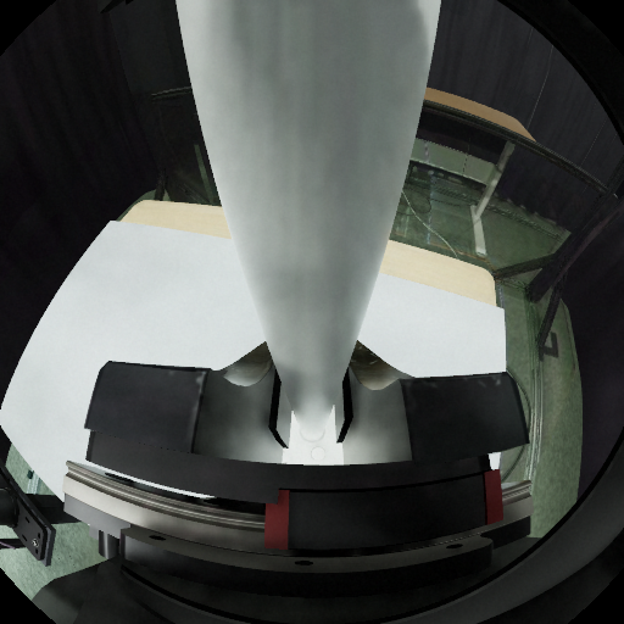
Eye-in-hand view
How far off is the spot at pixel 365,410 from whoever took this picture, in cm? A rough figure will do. 6 cm
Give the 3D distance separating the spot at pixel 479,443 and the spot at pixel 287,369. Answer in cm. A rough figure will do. 4 cm
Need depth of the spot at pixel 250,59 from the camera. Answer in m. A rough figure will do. 0.01 m
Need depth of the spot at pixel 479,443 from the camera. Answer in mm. 29 mm
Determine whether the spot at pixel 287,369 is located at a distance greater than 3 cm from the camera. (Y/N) Y
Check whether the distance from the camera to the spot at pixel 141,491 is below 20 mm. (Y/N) N
